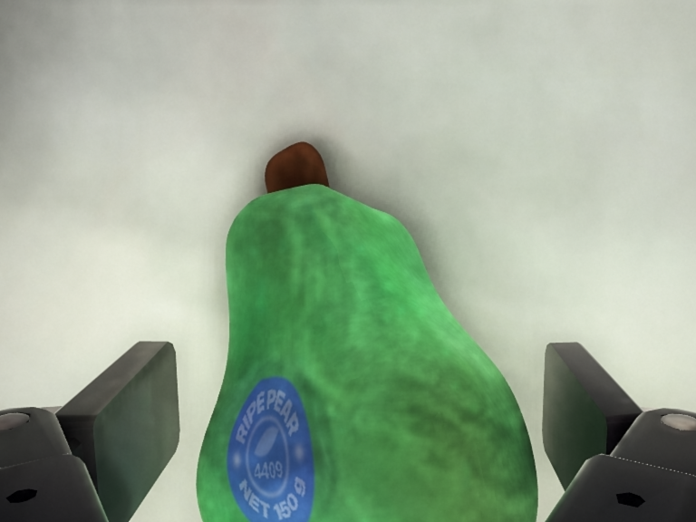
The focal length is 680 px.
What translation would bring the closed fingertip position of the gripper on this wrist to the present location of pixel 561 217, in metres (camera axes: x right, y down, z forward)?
(0.048, -0.034, 0.019)

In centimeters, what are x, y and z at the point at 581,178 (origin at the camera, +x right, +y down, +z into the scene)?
(5.5, -1.9, 15.8)

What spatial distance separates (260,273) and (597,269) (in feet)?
0.276

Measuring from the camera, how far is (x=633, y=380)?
166 mm

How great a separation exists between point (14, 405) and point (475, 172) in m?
0.128

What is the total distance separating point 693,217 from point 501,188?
4.6 centimetres

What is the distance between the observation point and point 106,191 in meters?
0.164

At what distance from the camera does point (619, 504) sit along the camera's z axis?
0.059 metres

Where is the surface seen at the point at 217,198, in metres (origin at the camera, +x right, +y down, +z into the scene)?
(-0.031, -0.015, 0.163)

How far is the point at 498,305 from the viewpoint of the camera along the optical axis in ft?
0.539

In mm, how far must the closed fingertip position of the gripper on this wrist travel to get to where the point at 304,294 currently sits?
31

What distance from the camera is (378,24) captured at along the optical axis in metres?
0.154

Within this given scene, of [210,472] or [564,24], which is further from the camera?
[564,24]

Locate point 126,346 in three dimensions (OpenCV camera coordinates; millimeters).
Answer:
(-54, 21, 171)

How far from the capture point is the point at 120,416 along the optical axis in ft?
0.351

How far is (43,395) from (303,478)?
9.8 cm

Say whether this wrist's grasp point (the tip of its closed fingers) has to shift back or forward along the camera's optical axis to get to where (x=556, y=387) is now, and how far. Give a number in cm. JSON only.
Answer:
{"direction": "back", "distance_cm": 2.0}

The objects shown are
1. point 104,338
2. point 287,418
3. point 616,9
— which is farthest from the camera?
point 104,338

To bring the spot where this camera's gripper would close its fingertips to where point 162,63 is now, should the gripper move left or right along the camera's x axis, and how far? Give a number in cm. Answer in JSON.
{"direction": "left", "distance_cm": 4.5}

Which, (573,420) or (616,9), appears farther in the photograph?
(616,9)

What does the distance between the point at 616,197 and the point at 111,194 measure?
119 millimetres

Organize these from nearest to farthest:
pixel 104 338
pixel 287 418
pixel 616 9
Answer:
1. pixel 287 418
2. pixel 616 9
3. pixel 104 338

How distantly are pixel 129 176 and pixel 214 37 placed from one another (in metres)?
0.038

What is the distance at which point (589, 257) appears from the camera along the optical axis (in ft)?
0.528

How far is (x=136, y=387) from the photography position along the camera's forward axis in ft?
0.373

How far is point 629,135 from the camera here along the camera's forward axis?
0.155 meters
